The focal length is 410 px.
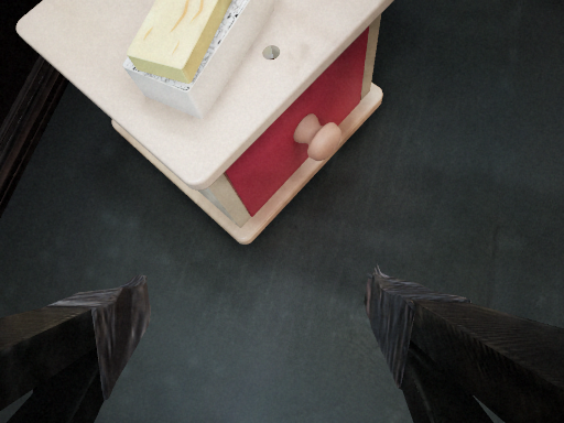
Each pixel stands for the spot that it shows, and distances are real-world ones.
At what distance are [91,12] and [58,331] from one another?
0.198 meters

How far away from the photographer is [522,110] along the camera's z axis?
0.946 ft

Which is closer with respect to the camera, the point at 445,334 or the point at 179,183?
the point at 445,334

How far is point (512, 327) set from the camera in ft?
0.228

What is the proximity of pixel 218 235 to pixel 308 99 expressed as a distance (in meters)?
0.116

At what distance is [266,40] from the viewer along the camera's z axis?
0.646ft

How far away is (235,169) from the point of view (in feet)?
0.683

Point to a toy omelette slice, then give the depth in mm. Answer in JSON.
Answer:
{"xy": [170, 25], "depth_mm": 162}

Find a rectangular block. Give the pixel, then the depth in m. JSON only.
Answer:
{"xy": [225, 41], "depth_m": 0.174}

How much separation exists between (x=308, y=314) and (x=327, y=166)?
104 millimetres

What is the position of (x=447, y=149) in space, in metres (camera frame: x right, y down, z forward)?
(0.116, -0.044, 0.286)

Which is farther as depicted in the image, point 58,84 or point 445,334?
point 58,84

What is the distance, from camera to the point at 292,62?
0.191 m

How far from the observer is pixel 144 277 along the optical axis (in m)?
0.118

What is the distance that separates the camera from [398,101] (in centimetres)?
30.2

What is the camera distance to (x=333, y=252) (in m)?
0.271

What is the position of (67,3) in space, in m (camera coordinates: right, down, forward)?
(-0.116, -0.113, 0.221)

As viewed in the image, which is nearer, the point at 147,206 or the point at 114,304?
the point at 114,304

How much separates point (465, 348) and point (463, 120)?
10.25 inches
